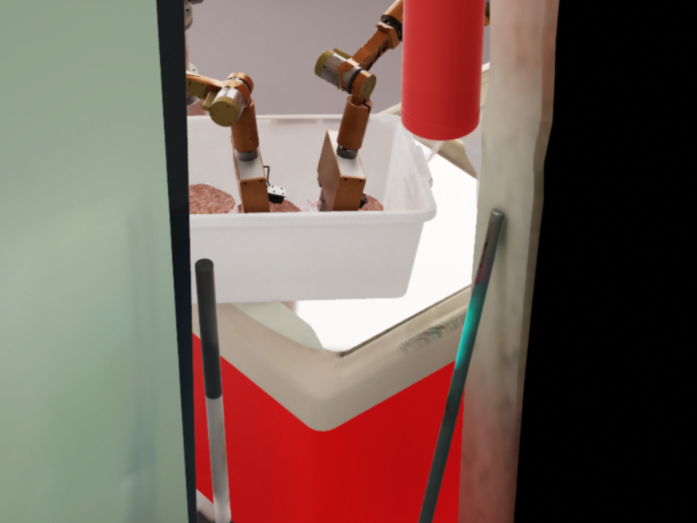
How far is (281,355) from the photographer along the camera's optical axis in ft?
11.204

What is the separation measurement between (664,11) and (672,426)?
98.0 centimetres

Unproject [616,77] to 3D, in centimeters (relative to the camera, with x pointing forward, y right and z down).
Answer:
(314.5, 41.2, -28.3)

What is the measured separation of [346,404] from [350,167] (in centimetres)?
39.3

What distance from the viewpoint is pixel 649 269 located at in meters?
3.494

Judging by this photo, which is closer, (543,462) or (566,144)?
(566,144)

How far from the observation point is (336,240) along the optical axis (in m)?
3.404

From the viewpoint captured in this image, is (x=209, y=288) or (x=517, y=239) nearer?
(x=209, y=288)

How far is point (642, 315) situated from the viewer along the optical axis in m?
3.557

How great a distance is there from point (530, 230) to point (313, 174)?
1.870 feet

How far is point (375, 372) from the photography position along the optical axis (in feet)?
11.171

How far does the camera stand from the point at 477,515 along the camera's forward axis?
368.9cm

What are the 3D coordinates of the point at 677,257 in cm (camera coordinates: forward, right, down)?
(353.6, 56.8, -0.8)

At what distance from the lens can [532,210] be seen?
3208 mm

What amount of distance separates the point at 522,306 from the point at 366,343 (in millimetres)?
281

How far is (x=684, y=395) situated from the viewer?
3.799 metres

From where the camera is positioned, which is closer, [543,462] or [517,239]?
[517,239]
